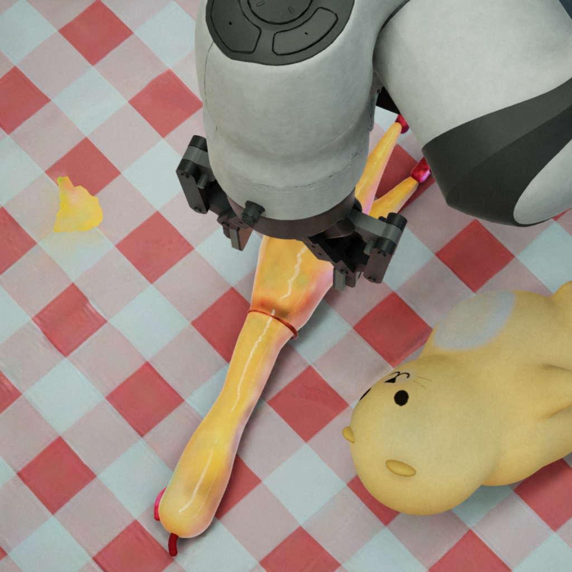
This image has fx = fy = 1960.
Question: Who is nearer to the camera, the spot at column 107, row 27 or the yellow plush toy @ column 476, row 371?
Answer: yellow plush toy @ column 476, row 371

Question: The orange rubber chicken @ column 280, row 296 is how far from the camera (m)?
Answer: 1.32

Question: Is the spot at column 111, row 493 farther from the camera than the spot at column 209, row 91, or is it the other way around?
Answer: spot at column 111, row 493

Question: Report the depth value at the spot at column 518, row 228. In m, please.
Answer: 1.39

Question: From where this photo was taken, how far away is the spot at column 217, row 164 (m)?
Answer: 1.03

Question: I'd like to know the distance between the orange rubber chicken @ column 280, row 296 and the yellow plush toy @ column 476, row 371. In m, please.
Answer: 0.16

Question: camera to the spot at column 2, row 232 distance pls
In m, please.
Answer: 1.40

